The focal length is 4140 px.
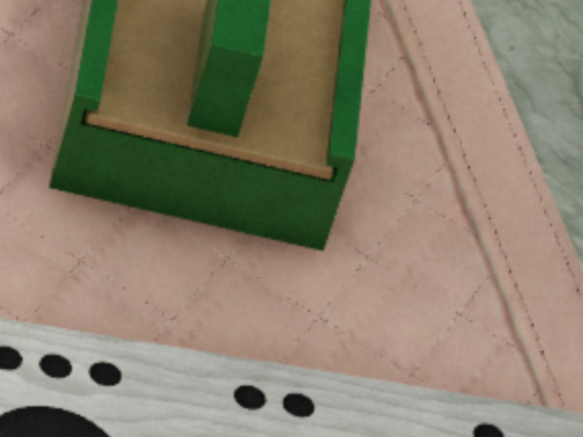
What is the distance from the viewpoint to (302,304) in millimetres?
783

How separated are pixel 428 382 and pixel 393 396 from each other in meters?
0.025

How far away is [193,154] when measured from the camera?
0.779m

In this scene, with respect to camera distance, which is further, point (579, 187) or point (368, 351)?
point (579, 187)

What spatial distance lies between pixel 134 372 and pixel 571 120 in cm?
28.6

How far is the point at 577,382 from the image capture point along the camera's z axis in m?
0.785

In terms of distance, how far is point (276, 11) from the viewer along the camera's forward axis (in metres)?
0.808

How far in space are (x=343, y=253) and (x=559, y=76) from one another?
23.1 cm

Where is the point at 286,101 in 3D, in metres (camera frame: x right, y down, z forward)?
(-0.001, -0.022, 0.790)

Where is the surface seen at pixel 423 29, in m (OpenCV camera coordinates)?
(0.027, -0.039, 0.848)

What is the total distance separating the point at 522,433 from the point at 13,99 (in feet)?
0.409

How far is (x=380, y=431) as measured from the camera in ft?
2.447

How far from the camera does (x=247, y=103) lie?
77.3 cm

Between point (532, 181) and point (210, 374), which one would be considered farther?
point (532, 181)

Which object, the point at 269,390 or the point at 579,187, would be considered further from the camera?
the point at 579,187

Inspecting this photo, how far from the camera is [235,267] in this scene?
786mm

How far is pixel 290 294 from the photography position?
78.4 cm
